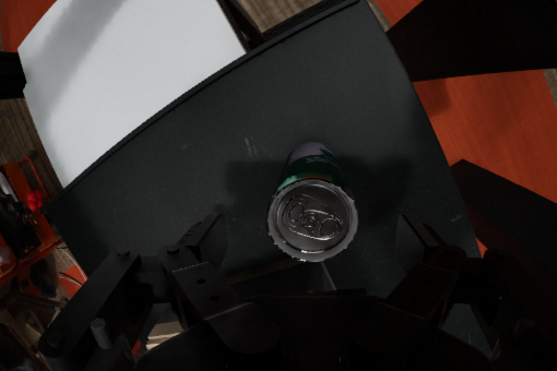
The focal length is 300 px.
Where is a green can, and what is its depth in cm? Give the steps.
Location: (311, 200)
Endpoints: (266, 221), (350, 187)
Span in the image = √((350 - 266)² + (221 - 187)²) = 91 px
True span ≈ 5.1 cm
Depth = focal length × true span / span in the image = 300 × 5.1 / 91 = 16.8 cm
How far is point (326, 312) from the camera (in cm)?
7.2
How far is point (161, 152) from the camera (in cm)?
29.0
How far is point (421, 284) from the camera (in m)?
0.073
